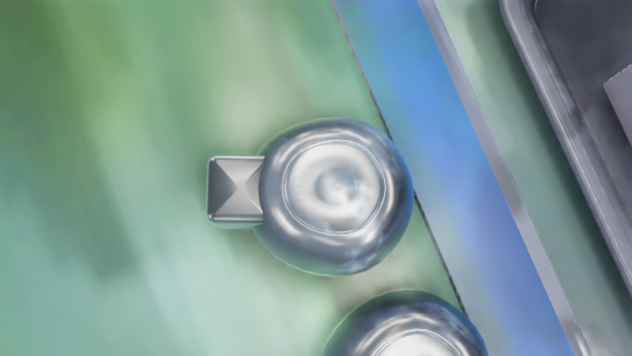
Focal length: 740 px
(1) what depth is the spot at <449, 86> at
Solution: About 38.5 cm.
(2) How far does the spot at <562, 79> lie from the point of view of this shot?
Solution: About 38.5 cm.
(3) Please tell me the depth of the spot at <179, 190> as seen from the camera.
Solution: About 38.0 cm.
